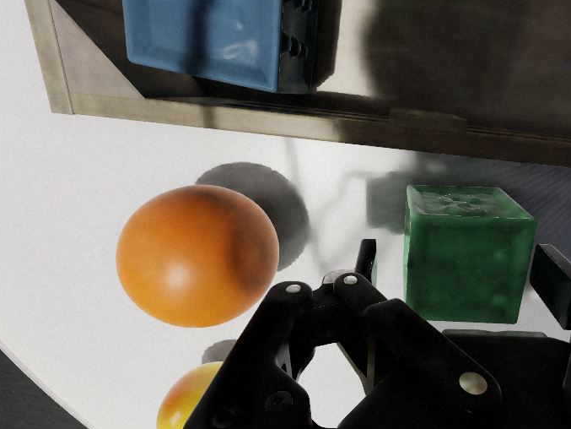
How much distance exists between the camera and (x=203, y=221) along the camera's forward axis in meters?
0.161

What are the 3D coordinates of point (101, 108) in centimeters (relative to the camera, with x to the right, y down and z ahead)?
(-6.4, -4.1, 16.1)

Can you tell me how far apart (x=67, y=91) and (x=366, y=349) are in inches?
5.92

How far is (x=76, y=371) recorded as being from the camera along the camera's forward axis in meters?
0.309

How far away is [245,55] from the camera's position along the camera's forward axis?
5.28 inches

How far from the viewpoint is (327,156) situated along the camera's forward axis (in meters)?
0.189

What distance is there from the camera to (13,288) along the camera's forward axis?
0.293 meters

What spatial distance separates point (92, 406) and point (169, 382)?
0.073 metres

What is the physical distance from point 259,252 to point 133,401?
0.213 m

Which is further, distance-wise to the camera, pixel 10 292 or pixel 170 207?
pixel 10 292

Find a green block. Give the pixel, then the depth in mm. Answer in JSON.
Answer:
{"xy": [477, 278], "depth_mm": 132}

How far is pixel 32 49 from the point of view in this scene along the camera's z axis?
224 millimetres

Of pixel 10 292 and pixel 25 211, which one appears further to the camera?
pixel 10 292

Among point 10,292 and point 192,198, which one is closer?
point 192,198

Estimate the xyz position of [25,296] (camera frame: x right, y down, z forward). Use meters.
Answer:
(-0.161, 0.058, 0.293)

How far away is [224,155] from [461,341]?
16.5cm

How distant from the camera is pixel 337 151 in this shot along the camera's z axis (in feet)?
0.610

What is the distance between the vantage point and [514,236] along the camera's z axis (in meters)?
0.122

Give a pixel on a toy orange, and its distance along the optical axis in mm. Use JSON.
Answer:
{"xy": [209, 276], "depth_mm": 157}
